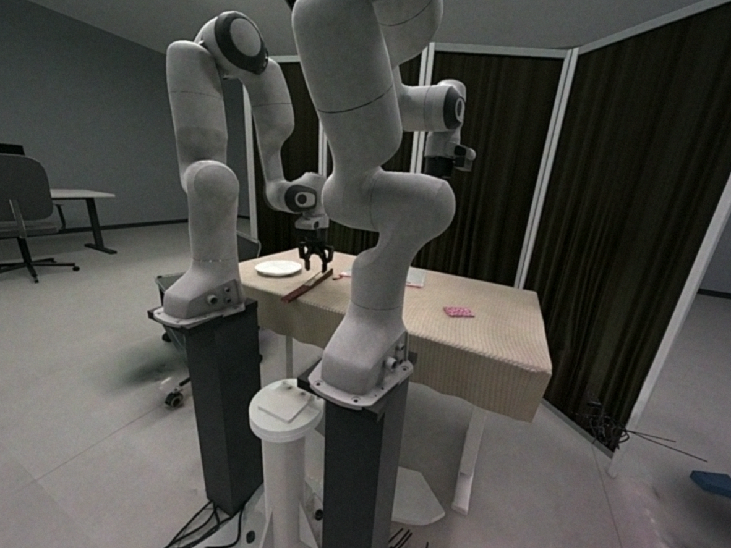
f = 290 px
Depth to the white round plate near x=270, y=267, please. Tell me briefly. Somewhere near 1.213 metres.
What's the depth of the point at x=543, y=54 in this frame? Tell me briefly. 1.235 metres or so.
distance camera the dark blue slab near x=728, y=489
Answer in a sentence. The depth is 1.106 metres.
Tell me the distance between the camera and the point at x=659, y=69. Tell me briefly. Maybe 0.955 metres.
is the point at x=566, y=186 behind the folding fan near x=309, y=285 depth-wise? yes
